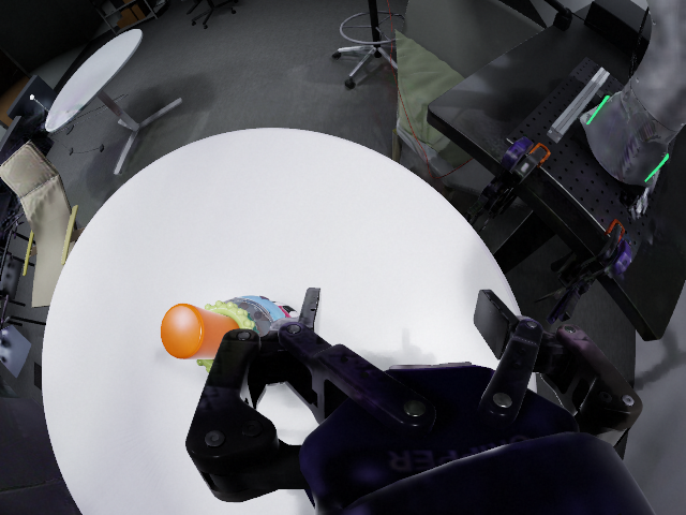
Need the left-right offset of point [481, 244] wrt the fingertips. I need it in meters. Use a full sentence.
Lining my fingers up with point [481, 244] takes a sideways move of 0.149 m to the right.

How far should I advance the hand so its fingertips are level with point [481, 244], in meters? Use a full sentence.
The fingertips would come level with point [481, 244] after a forward move of 0.204 m.

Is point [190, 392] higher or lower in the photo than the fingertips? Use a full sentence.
In the photo, point [190, 392] appears lower than the fingertips.

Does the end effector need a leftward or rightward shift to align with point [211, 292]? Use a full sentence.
With the gripper as reference, point [211, 292] sits to the left.

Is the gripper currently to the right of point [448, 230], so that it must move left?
no

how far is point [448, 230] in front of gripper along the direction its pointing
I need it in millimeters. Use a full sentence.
The approach-axis offset between the TCP and point [448, 230] is 222 mm.

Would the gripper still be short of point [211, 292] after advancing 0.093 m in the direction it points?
yes

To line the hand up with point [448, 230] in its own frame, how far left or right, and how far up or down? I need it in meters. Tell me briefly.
Go 0.106 m to the right and 0.022 m down.

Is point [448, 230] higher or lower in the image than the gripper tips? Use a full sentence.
Point [448, 230] is higher in the image.

